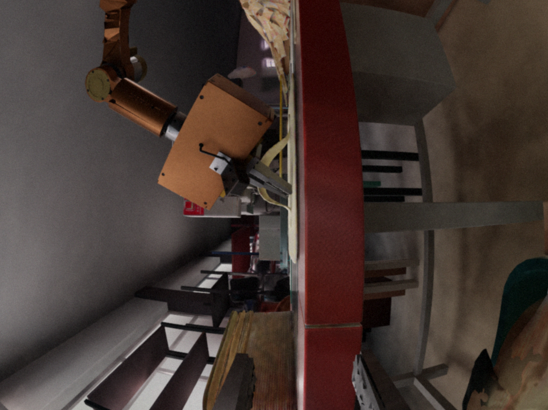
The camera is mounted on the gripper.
The horizontal offset in the image from the tool tip to the spot at (116, 87) is 20.4 centimetres left.
The left-right offset of the spot at (340, 150) with respect to the end effector is 3.7 centimetres right.
Distance from the claw tips to the spot at (256, 177) is estimated at 25.8 centimetres.
